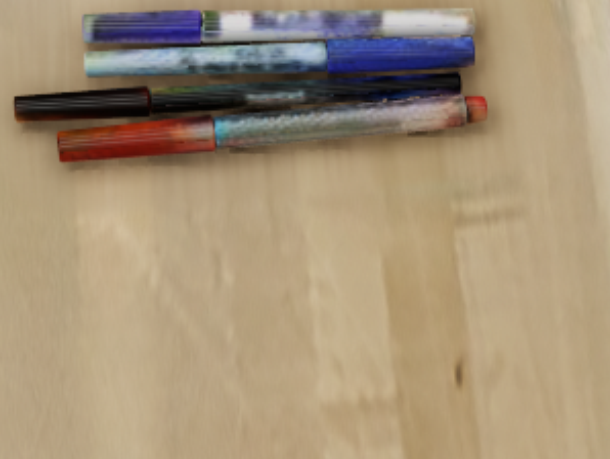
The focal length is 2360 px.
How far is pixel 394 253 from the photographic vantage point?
0.828 metres

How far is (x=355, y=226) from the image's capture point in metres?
0.832

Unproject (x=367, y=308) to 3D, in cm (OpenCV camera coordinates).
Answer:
(2.2, 2.7, 81.9)

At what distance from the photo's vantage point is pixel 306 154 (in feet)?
2.765

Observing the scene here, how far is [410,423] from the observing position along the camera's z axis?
0.802 m

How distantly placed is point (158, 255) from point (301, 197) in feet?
0.181

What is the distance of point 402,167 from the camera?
0.842 metres

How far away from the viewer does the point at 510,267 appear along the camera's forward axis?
0.827 meters

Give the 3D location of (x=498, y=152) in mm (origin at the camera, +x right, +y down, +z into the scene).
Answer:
(69, -28, 846)

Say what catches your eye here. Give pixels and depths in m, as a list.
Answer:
- black pen [303, 93]: 0.844 m
- blue marker [146, 66]: 0.846 m

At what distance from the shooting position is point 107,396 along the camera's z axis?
0.802 meters

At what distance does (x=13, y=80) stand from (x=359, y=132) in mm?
126

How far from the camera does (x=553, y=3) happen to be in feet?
2.864

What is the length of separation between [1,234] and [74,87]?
63mm

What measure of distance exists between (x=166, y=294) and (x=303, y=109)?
3.26 inches
